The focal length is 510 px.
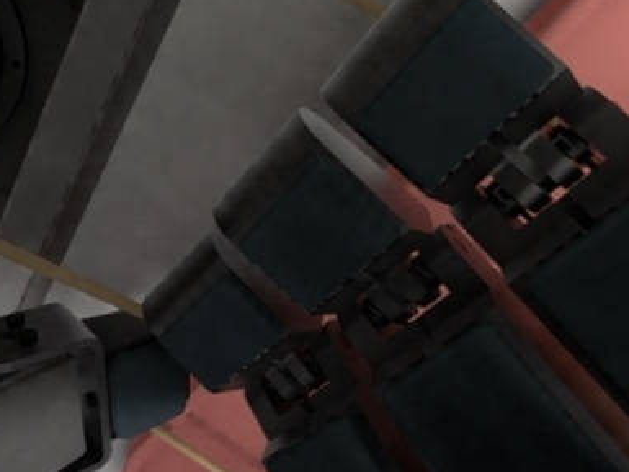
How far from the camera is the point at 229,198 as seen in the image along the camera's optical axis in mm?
92

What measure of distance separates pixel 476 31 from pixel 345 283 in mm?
42

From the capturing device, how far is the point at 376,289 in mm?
98

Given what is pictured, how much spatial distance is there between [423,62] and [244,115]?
75mm

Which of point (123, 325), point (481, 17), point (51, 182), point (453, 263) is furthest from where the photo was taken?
point (51, 182)

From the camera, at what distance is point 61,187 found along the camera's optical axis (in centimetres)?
15.4

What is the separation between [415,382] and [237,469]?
0.125 metres

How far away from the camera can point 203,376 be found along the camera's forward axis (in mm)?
101

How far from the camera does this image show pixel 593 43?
0.146 meters

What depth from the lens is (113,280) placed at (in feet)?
0.500

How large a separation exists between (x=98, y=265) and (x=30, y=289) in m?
0.046

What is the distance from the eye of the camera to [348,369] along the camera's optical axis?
102mm

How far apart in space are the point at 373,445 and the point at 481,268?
3.7 centimetres

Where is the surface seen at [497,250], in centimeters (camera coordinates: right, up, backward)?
(2.9, -0.3, -8.7)

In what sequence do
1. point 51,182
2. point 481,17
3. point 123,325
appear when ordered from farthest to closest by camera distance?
point 51,182
point 123,325
point 481,17

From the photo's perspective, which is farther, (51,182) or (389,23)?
(51,182)

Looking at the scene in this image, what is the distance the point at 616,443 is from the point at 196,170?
4.37 inches

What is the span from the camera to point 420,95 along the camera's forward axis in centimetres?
7.6

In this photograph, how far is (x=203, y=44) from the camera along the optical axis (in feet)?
0.432

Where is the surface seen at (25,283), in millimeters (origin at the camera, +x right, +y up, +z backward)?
(-100, -16, -164)

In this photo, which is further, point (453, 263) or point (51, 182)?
point (51, 182)

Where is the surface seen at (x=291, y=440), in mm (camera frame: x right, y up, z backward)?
(-5, -41, -102)

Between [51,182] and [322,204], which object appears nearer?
[322,204]
